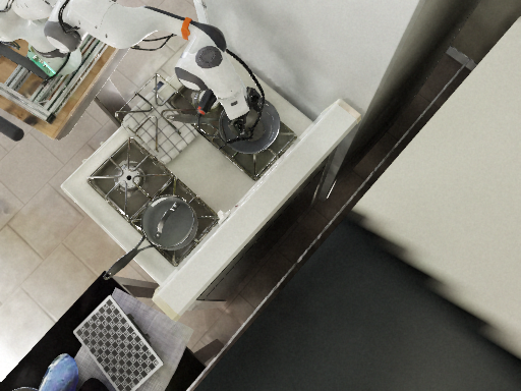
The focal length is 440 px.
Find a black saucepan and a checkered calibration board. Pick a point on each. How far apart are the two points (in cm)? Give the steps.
Black saucepan: at (113, 269), depth: about 130.1 cm
Checkered calibration board: at (107, 334), depth: about 152.3 cm
Offset in the image plane: about 27.9 cm
Depth offset = 152.3 - 130.1 = 22.2 cm
Total distance = sqrt(offset in the image plane^2 + depth offset^2) = sqrt(27.9^2 + 22.2^2) = 35.7 cm
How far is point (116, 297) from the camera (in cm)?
158.5
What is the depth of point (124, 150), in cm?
155.7
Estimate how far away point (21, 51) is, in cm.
184.8
